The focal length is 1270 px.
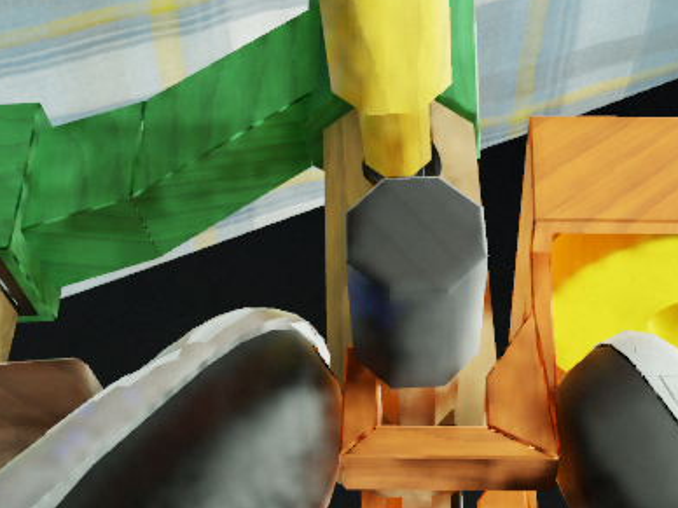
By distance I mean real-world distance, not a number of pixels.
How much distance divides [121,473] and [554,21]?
28.5 centimetres

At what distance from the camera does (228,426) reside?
5.06 inches

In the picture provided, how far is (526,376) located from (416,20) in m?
0.042

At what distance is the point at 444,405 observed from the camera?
0.150 m

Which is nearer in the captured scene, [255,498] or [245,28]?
[255,498]

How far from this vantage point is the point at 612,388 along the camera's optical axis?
136mm

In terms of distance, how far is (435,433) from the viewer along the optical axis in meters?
0.138

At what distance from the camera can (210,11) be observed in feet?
1.070

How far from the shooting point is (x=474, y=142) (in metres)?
0.183

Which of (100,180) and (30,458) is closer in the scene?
(30,458)

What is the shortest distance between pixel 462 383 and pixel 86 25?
0.626 feet

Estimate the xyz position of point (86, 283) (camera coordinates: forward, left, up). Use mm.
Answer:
(402, 78, -9)

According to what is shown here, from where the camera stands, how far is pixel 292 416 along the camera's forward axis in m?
0.132

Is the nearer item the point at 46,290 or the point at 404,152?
the point at 404,152

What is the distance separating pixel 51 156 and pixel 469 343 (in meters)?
0.079

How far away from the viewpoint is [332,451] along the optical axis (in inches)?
5.42

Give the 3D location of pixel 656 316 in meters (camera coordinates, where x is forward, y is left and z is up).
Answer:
(0.177, -0.045, -0.009)
